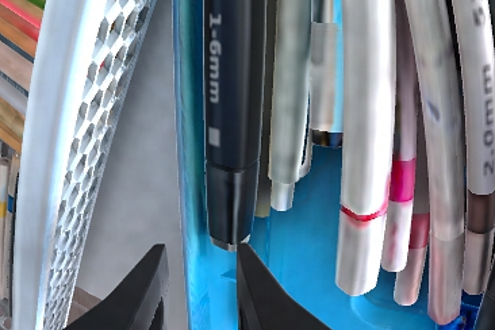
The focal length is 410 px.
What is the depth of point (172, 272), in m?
0.191
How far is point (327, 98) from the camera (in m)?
0.111
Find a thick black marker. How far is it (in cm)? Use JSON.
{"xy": [230, 16], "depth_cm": 11.2}
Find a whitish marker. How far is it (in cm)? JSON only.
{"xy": [444, 138], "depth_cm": 9.6}
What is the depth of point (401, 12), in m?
0.096
